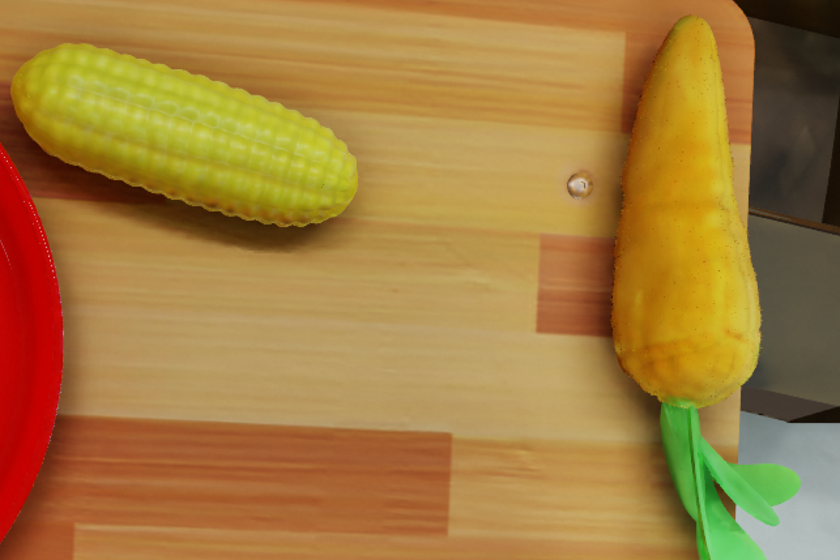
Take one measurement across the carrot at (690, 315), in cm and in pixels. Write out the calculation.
True size: about 3.9 cm
Opposite edges: (611, 331), (758, 303)
Size in the image = sqrt((758 - 611)^2 + (331 - 303)^2) = 150 px
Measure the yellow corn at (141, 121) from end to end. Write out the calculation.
True size: about 9.2 cm
Opposite edges: (13, 79), (355, 193)
Size in the image = sqrt((355 - 13)^2 + (193 - 79)^2) = 360 px
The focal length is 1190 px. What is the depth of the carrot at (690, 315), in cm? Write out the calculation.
Distance = focal length * true size / size in the image = 1190 * 3.9 / 150 = 30.9 cm
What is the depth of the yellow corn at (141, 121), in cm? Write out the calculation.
Distance = focal length * true size / size in the image = 1190 * 9.2 / 360 = 30.4 cm
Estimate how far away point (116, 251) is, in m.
0.329
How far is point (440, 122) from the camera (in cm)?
34.2
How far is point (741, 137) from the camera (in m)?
0.356
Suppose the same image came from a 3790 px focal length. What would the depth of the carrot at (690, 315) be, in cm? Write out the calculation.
Distance = focal length * true size / size in the image = 3790 * 3.9 / 150 = 98.5 cm
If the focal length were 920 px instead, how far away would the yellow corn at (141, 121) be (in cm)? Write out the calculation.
Distance = focal length * true size / size in the image = 920 * 9.2 / 360 = 23.5 cm
